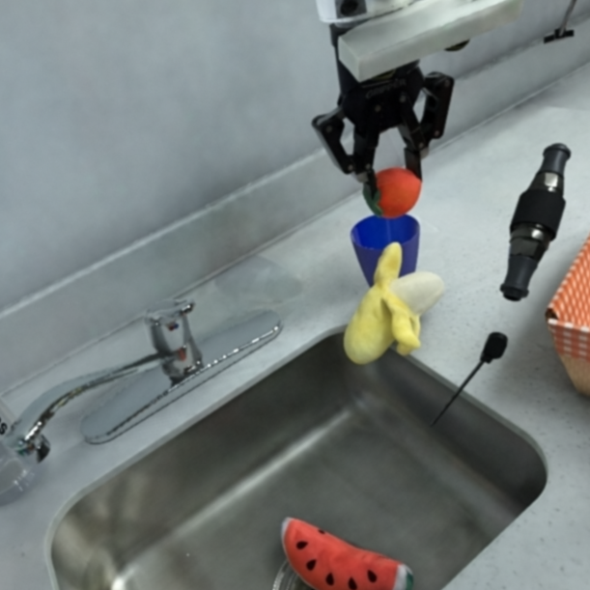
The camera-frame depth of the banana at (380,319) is 524 mm.
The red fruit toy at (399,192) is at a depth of 522 mm.
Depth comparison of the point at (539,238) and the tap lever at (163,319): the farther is the tap lever at (163,319).
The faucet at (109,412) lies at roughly 533 mm from the camera.
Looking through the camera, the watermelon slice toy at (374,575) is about 473 mm away.
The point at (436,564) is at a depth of 513 mm.
